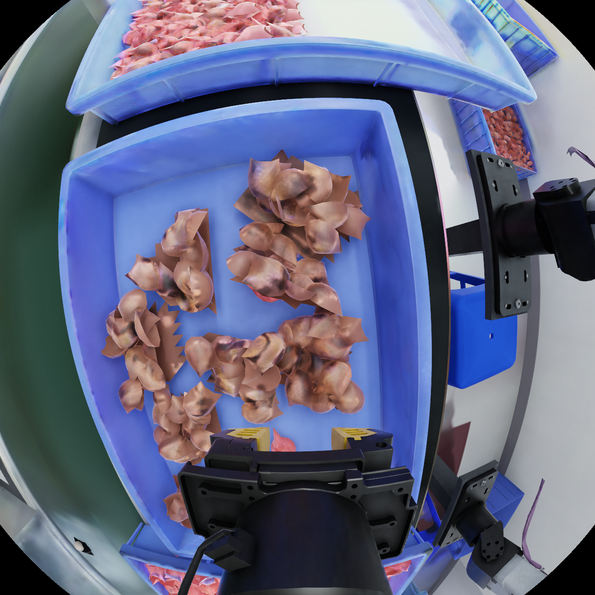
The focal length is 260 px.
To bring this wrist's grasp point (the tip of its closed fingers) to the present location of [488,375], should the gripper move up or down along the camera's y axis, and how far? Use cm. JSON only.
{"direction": "down", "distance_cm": 12.6}

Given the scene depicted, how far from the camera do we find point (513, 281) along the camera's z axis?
0.761ft

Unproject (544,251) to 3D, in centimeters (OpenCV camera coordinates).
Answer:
(25.3, -4.7, 17.5)

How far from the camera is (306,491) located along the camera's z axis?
7.8 centimetres

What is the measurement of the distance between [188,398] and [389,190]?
225mm

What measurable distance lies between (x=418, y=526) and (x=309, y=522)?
2.064 metres

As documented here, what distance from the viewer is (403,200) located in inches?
6.24

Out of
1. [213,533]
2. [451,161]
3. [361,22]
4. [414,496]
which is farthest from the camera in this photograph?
[451,161]

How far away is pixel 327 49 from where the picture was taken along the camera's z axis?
14.9 centimetres

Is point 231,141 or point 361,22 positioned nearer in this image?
point 231,141

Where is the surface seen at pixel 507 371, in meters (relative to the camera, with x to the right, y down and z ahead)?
(1.207, 0.424, 1.096)

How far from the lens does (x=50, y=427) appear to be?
24.5 cm

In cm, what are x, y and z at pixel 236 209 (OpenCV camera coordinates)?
(-5.5, -7.9, 21.9)

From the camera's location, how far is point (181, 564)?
17.8 cm

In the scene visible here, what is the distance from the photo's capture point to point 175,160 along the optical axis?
0.184 meters

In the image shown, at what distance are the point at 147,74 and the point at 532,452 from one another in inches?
81.87

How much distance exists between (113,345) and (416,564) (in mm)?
479

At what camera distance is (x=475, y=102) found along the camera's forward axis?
217mm

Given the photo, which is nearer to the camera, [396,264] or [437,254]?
[396,264]

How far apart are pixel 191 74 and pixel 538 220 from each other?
36.6 cm

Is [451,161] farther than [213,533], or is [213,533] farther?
[451,161]

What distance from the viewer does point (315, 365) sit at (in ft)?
0.681

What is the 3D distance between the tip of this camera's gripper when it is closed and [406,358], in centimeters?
10.1

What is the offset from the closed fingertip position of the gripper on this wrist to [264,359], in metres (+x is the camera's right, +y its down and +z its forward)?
(-0.027, -0.059, 0.013)

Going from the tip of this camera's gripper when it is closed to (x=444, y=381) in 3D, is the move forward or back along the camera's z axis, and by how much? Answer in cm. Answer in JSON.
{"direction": "forward", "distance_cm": 7.1}

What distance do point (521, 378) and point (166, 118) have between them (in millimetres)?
1896

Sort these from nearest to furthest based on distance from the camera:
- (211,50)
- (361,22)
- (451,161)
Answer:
(211,50)
(361,22)
(451,161)
